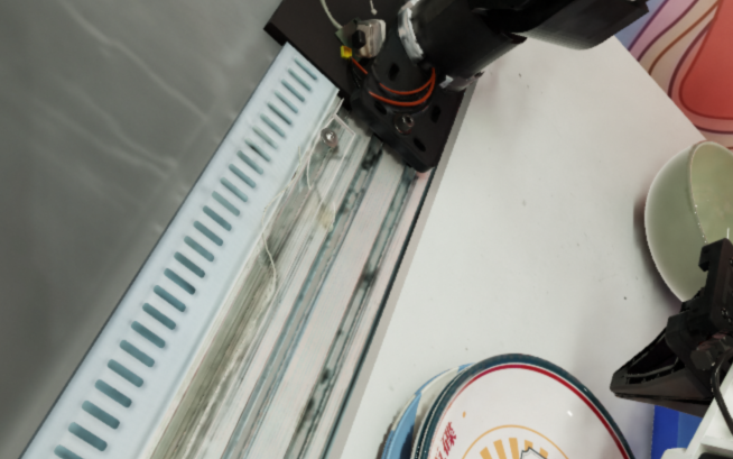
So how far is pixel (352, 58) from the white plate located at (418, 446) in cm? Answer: The real-world distance between pixel (352, 58) and the white plate located at (418, 446) is approximately 25.3 cm.
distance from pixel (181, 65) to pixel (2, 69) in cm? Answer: The distance separating pixel (181, 65) and pixel (2, 69) is roughly 9.7 cm.
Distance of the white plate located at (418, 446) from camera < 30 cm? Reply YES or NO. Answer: NO
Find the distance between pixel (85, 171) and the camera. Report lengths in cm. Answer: In this image, the depth of pixel (85, 171) is roughly 43.1 cm.
